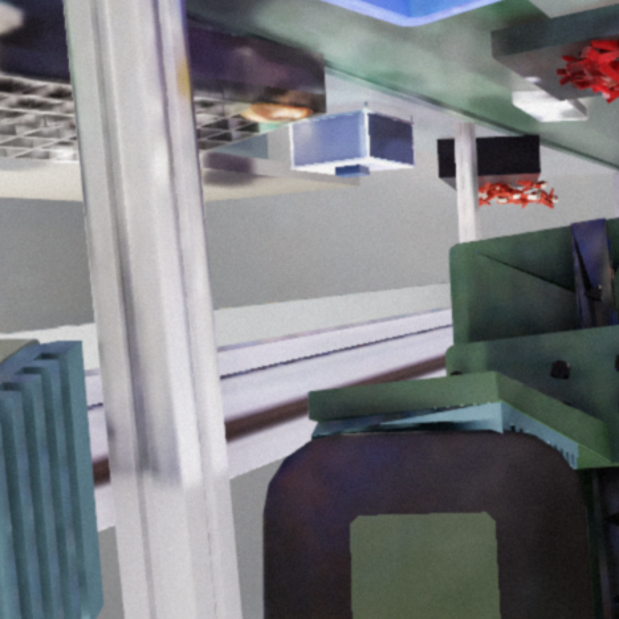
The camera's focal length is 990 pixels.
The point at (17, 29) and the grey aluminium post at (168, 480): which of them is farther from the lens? point at (17, 29)
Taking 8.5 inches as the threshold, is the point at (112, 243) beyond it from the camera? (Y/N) Y.
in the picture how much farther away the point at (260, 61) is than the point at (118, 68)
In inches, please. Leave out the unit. 40.4
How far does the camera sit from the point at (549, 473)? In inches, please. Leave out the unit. 4.3
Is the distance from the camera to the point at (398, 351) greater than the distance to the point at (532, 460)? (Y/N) Y.
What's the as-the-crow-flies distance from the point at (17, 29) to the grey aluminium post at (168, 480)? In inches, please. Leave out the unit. 33.8
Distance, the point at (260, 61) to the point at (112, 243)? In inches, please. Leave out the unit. 42.3
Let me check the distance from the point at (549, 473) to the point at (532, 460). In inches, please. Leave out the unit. 0.1
